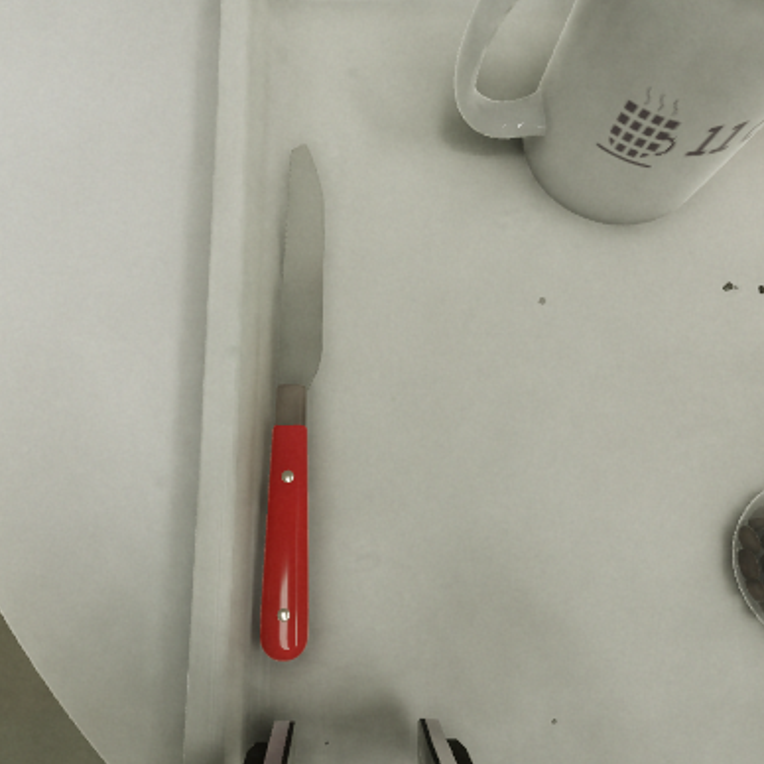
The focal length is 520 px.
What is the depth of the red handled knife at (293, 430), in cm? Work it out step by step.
Actual size ≈ 20.8 cm
Edge pixels: (282, 661), (307, 148)
Size in pixels = √((307 - 282)² + (661 - 148)²) = 514 px
Distance = focal length × actual size / size in pixels = 520 × 20.8 / 514 = 21.0 cm
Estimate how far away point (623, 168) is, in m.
0.192
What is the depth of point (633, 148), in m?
0.184
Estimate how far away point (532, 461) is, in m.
0.205
